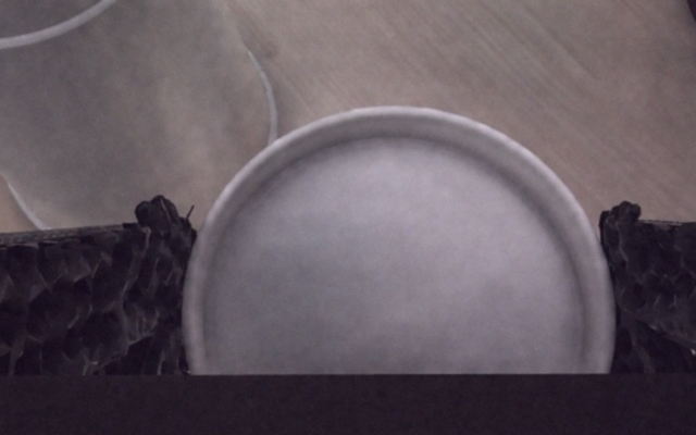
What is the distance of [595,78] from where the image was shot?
0.800ft

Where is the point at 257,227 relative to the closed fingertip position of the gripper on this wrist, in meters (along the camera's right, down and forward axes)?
(-0.021, -0.005, 0.003)

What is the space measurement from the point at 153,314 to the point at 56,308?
24mm

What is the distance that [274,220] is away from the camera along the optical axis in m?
0.11

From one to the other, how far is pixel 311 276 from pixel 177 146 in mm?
88

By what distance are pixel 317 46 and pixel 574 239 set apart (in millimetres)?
163

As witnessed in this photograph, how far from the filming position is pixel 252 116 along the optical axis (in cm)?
21.2

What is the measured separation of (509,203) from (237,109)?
0.354 ft

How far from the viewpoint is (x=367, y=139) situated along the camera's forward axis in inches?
4.50

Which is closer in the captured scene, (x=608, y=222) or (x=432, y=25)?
(x=608, y=222)

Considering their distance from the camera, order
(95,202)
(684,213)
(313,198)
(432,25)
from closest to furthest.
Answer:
1. (313,198)
2. (95,202)
3. (684,213)
4. (432,25)

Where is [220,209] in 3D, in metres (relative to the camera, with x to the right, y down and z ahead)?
(-0.018, -0.001, 0.103)

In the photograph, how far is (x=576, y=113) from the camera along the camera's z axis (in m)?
0.24

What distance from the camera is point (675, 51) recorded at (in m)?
0.25

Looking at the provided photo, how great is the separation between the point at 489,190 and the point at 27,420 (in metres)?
0.10

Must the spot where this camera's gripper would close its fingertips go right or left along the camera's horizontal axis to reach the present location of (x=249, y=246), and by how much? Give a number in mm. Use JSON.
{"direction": "left", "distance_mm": 22}

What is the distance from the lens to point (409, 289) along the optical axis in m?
0.11

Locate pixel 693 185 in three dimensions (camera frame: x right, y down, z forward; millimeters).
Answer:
(110, -10, 231)

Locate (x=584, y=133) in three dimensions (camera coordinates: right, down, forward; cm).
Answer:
(7.7, -2.8, 23.7)

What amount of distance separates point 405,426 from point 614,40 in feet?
0.83

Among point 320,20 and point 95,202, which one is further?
point 320,20

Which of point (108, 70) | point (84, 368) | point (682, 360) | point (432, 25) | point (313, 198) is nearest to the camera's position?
point (84, 368)

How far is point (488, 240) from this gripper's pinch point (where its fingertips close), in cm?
1.5

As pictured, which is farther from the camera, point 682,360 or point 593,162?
point 593,162

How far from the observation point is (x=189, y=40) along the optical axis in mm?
163

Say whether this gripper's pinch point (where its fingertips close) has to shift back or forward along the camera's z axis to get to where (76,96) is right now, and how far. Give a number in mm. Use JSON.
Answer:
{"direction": "forward", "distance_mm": 43}

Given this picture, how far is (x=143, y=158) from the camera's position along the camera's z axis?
6.95 inches
